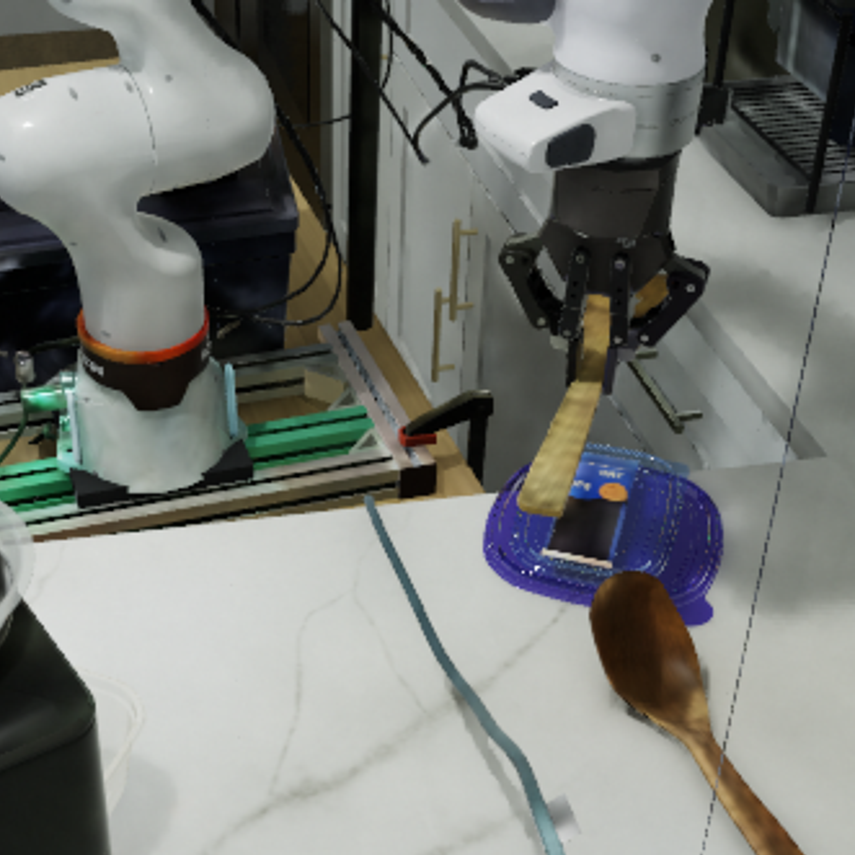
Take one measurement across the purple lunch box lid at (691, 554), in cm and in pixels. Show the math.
True size ≈ 3.5 cm
Edges: (672, 551), (720, 559)
Size in the image = √((720 - 672)² + (559 - 551)²) = 49 px
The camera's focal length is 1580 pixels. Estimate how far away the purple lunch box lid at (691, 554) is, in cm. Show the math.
Depth = focal length · true size / size in the image = 1580 · 3.5 / 49 = 112.9 cm
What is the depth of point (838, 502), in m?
1.21
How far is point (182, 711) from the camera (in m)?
1.03
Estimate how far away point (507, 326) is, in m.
2.16
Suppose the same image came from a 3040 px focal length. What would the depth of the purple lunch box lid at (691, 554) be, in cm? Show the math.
Depth = focal length · true size / size in the image = 3040 · 3.5 / 49 = 217.1 cm
